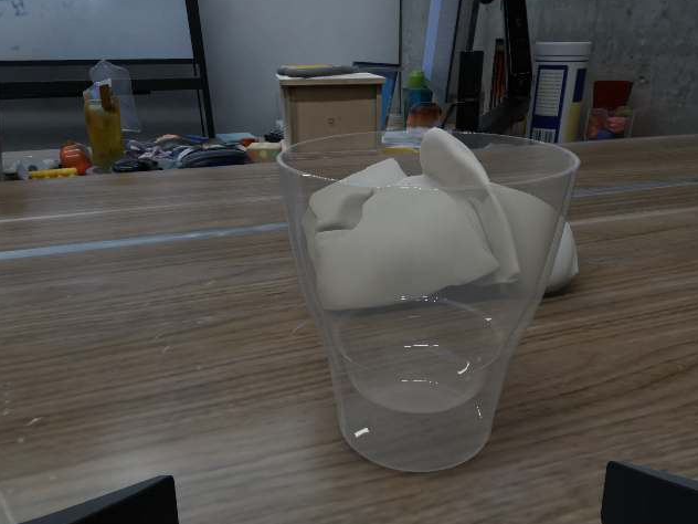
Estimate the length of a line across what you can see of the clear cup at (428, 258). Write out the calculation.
Real span ~ 12.9 cm
Edge pixels: (428, 130), (428, 471)
Span in the image = 471 - 130 = 341 px
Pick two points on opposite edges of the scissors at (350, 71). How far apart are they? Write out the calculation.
Real span ~ 18.3 cm
Edge pixels: (276, 71), (395, 71)
Span in the image = 395 - 276 = 119 px
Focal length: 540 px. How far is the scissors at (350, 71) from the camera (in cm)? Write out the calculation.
Depth = focal length * real span / span in the image = 540 * 18.3 / 119 = 83.0 cm
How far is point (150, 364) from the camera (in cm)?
25.9
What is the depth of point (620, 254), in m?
0.387
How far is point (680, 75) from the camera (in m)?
1.066
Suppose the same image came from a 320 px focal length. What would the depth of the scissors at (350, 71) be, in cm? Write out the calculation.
Depth = focal length * real span / span in the image = 320 * 18.3 / 119 = 49.2 cm
